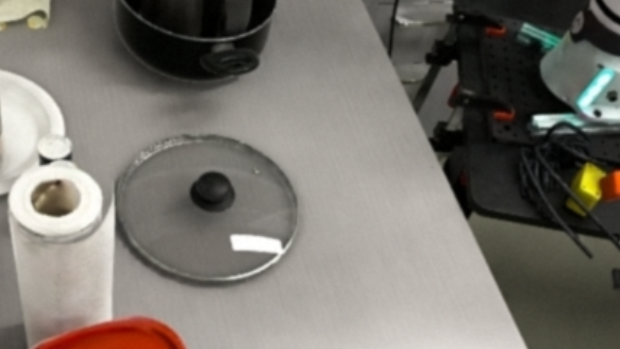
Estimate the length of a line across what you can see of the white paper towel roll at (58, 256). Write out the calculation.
Physical size ≈ 9.2 cm
Edge pixels: (14, 256), (112, 256)
Apparent size = 112 − 14 = 98 px
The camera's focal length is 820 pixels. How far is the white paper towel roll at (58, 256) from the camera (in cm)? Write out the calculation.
Depth = focal length × physical size ÷ apparent size = 820 × 9.2 ÷ 98 = 77.0 cm
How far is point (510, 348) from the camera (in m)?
1.100
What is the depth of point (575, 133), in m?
1.307
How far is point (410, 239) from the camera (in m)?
1.168
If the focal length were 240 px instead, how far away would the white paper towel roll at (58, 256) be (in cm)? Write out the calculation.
Depth = focal length × physical size ÷ apparent size = 240 × 9.2 ÷ 98 = 22.5 cm
